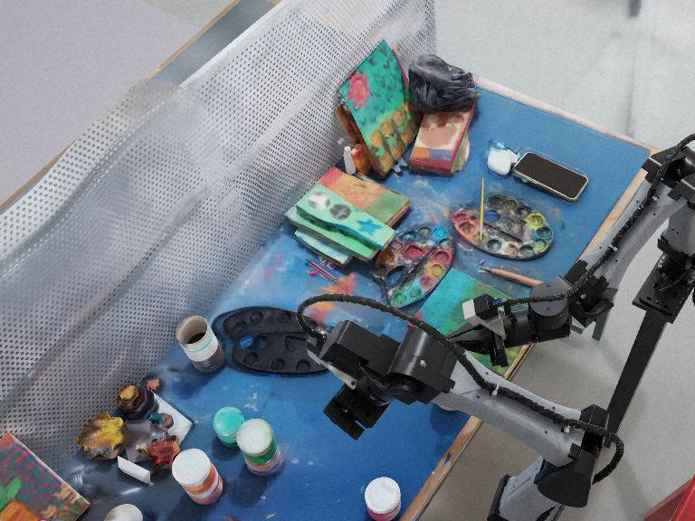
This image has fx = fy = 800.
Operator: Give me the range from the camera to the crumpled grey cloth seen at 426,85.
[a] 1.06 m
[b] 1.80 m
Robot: b
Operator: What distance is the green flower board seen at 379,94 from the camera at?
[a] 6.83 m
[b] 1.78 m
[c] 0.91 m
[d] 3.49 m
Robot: b
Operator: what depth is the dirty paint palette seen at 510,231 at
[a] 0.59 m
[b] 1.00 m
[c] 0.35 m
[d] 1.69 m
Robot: d
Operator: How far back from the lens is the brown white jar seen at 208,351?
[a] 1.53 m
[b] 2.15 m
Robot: a
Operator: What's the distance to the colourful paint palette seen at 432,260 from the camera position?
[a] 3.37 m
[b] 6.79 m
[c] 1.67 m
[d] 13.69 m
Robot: c
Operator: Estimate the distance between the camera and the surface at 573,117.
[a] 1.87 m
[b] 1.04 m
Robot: a
